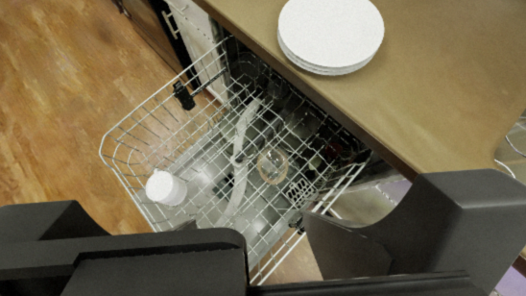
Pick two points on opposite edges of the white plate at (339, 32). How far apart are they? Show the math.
Actual size ≈ 20.3 cm
Opposite edges: (278, 26), (383, 26)
Size in pixels = 383 - 278 = 105 px
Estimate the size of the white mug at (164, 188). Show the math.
Actual size ≈ 11.7 cm
Opposite edges: (147, 180), (184, 198)
Size in pixels = √((184 - 147)² + (198 - 180)²) = 41 px
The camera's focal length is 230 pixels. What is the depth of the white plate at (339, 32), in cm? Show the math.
Depth = focal length · actual size / size in pixels = 230 · 20.3 / 105 = 44.5 cm
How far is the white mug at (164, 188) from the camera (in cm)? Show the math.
Depth = focal length · actual size / size in pixels = 230 · 11.7 / 41 = 65.6 cm
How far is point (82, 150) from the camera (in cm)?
140.4
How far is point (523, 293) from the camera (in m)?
0.41
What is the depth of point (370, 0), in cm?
53.2
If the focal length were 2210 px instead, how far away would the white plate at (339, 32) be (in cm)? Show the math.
Depth = focal length · actual size / size in pixels = 2210 · 20.3 / 105 = 427.3 cm
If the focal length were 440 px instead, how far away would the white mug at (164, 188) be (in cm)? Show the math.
Depth = focal length · actual size / size in pixels = 440 · 11.7 / 41 = 125.6 cm
